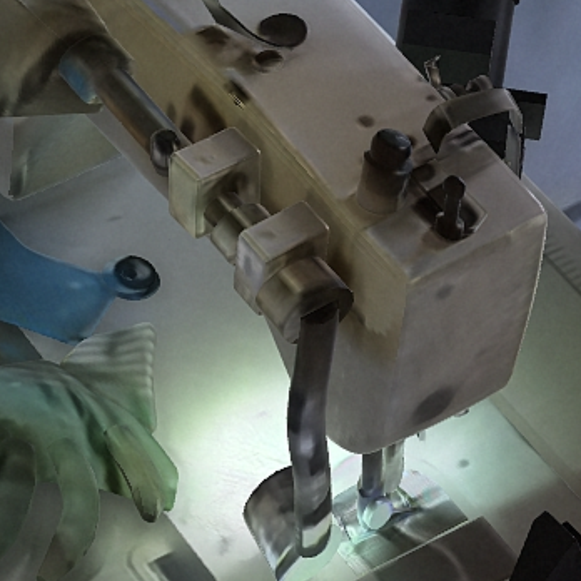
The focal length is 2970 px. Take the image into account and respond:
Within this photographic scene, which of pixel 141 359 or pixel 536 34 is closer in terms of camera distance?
pixel 141 359

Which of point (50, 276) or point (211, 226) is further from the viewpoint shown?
point (50, 276)

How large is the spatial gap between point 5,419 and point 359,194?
0.27 m

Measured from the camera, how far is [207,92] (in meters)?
1.30

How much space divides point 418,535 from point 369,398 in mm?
145

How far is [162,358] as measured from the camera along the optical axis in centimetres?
147.3

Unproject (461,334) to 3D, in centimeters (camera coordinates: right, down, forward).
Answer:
(7.3, 1.9, 126.5)

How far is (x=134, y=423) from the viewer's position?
4.678 ft

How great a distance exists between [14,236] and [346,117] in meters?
0.29

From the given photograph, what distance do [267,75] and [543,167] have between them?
1065mm

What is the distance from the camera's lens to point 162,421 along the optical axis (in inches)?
56.88

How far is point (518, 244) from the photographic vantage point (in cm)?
124.2

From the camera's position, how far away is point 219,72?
1291 mm

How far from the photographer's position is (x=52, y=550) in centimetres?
136.9

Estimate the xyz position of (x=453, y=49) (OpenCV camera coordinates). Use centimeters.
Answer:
(7.6, -11.3, 139.4)

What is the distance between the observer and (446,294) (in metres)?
1.24

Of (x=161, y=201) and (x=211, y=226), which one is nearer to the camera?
(x=211, y=226)
